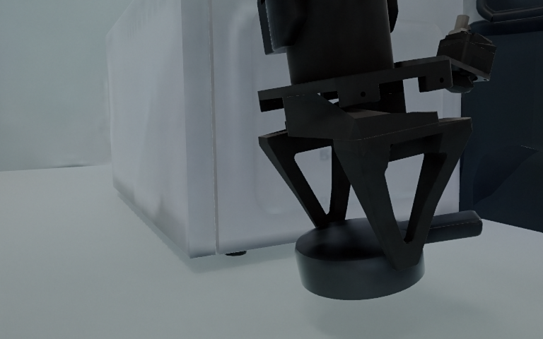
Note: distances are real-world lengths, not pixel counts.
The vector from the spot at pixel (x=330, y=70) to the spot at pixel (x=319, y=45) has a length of 1.4 cm.
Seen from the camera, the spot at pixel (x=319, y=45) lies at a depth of 23.3 cm.
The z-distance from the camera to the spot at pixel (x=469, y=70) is 28.0 cm.
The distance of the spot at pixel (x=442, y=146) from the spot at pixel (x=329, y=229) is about 9.1 cm.
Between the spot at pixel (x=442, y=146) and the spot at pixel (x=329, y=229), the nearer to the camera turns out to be the spot at pixel (x=442, y=146).
